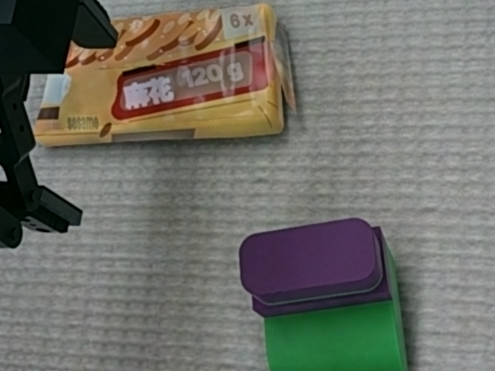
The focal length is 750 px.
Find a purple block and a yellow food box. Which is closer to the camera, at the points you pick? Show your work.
Purple block: pixel (274, 257), depth ~ 32.5 cm
Yellow food box: pixel (176, 79), depth ~ 42.6 cm
Comparison: 32.5 < 42.6
Closer: purple block
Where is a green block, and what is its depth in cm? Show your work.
Position in the image: (338, 350)
Edges: (263, 325), (399, 308)
Size in pixels = sqrt((399 - 263)**2 + (325 - 308)**2) = 137 px
Real size ~ 6.5 cm
Depth = focal length * real size / size in pixels = 750 * 6.5 / 137 = 35.6 cm
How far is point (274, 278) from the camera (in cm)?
32.2
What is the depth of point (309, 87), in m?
0.431
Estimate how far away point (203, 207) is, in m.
0.427
